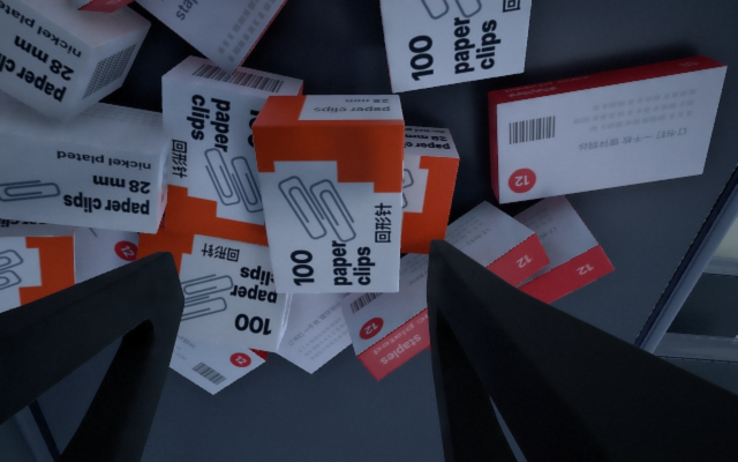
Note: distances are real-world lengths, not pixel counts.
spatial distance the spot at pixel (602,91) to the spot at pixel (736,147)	0.065 m
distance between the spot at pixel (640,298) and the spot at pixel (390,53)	0.158 m
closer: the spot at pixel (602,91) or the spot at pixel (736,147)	the spot at pixel (602,91)
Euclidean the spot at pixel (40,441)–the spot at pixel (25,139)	0.220 m
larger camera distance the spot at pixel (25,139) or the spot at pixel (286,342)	the spot at pixel (286,342)
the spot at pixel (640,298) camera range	0.206 m
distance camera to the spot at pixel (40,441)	0.258 m
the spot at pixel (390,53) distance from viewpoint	0.123 m
